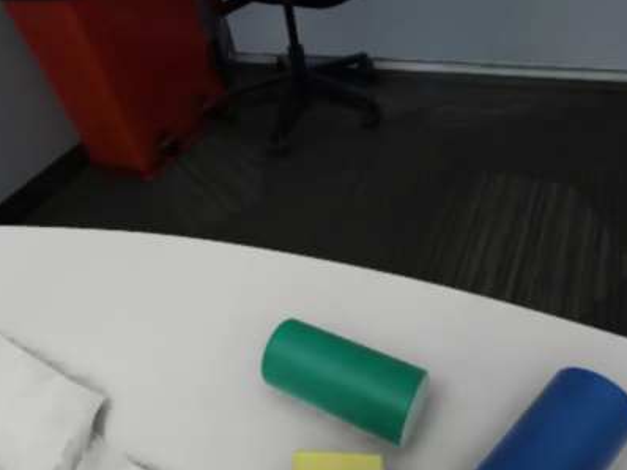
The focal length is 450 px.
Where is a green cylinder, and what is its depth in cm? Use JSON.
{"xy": [295, 355], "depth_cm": 17.3}
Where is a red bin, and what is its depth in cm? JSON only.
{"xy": [139, 81], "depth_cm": 146.9}
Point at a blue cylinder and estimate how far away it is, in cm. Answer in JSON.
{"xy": [572, 464], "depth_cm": 13.4}
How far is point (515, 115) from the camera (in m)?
1.562
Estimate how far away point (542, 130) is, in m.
1.486
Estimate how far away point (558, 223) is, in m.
1.201
